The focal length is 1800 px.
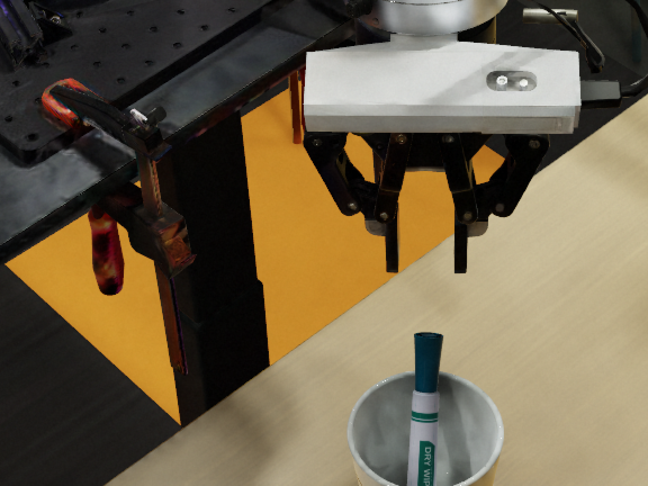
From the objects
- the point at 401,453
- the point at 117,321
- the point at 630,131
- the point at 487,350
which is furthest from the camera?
the point at 117,321

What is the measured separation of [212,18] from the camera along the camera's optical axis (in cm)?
126.2

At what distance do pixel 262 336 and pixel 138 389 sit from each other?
68.4 cm

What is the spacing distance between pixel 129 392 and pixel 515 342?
1019 mm

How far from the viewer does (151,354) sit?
2.24 metres

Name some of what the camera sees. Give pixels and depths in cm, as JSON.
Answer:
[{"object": "marker", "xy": [423, 446], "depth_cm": 111.9}]

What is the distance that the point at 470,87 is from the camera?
0.88 m

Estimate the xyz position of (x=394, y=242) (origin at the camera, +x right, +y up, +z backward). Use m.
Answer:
(0.041, 0.000, -1.043)

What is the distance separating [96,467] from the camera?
2125mm

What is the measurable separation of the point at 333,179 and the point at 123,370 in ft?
4.11

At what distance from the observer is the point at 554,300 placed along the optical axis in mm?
1286

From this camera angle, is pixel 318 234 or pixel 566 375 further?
pixel 318 234

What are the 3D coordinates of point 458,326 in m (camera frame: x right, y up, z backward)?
(0.095, -0.059, -1.274)

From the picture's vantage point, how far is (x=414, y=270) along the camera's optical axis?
1.31 meters

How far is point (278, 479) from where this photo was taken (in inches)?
46.82

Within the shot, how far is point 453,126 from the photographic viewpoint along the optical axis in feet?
2.91

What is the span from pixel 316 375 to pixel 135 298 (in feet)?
3.56

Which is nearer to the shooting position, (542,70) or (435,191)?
(542,70)
